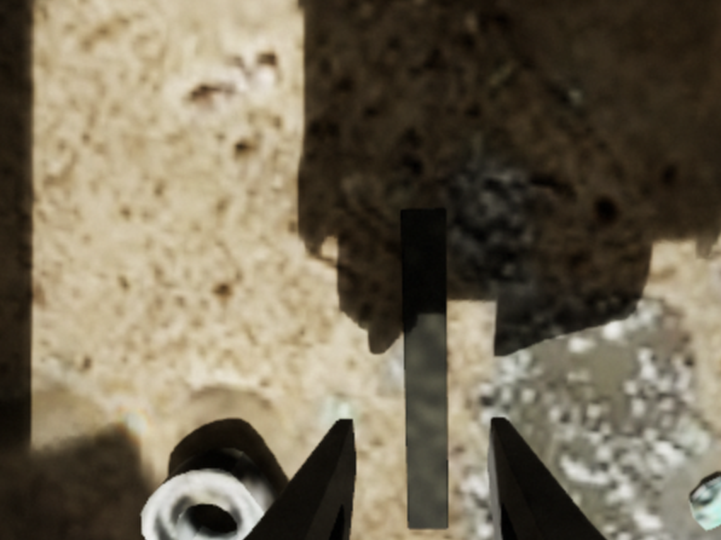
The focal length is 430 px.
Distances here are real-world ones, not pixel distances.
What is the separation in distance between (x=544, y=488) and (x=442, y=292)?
4.9 cm

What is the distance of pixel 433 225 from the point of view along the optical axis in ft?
0.326

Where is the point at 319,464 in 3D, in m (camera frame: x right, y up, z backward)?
(-0.005, -0.030, -0.074)

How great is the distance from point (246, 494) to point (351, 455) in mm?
40

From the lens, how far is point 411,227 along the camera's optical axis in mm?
100

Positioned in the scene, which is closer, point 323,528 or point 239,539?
point 323,528

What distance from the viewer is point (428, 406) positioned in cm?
11.0

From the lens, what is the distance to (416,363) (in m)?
0.108

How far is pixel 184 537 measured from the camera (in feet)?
0.401

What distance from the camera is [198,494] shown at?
11.7cm

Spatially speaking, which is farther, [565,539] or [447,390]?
[447,390]

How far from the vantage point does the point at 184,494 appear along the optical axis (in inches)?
4.63

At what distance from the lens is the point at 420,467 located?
0.373 ft

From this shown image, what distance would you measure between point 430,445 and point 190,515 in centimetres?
6.6

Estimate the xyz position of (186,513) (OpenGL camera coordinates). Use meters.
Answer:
(-0.042, -0.061, -0.124)

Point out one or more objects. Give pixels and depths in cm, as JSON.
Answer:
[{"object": "pale turquoise gasket scrap", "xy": [708, 496], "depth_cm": 10.3}]
